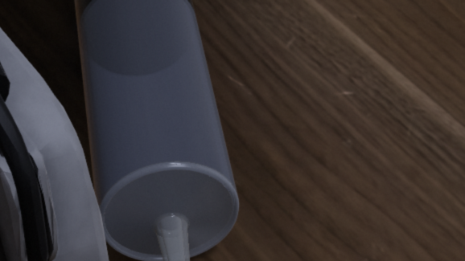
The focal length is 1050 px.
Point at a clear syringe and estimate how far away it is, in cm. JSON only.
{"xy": [160, 112], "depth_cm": 34.5}
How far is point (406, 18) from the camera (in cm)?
46.8
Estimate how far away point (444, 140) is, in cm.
41.0
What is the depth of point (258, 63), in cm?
44.3
